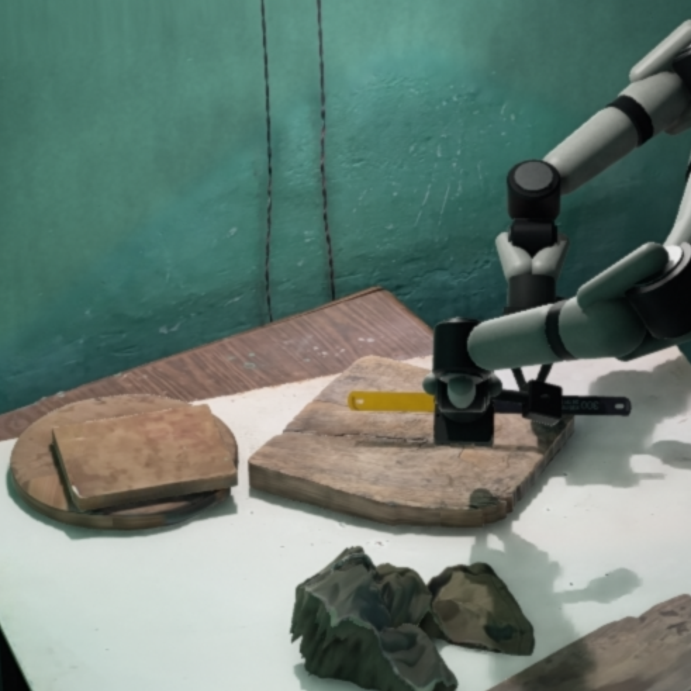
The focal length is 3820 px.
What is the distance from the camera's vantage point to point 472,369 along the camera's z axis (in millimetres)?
4090

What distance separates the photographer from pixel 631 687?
406.3 centimetres

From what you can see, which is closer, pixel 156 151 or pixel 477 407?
pixel 477 407

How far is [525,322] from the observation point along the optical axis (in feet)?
13.19

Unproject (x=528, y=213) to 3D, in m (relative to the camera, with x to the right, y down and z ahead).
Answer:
(0.216, -0.156, 4.501)

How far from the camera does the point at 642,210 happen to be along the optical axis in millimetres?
4919

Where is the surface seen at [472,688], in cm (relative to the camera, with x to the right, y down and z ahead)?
(13.5, 36.7, 408.6)

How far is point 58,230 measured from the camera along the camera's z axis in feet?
15.23

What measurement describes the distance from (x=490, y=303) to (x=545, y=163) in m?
0.43

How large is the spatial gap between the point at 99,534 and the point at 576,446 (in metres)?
0.58

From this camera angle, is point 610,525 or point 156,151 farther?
point 156,151

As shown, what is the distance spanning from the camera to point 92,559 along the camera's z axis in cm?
431.2

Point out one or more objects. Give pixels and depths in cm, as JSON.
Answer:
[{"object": "round wooden board", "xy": [27, 455], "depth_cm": 445.9}, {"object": "olive green cloth", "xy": [339, 619], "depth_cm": 408.0}, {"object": "grey brown wooden plank", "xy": [632, 667], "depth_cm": 409.3}, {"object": "rectangular wooden block", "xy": [102, 472], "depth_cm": 439.1}]

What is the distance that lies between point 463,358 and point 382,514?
0.33 m

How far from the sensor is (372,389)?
179.15 inches

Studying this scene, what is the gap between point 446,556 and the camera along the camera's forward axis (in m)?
4.30

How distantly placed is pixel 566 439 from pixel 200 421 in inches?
16.97
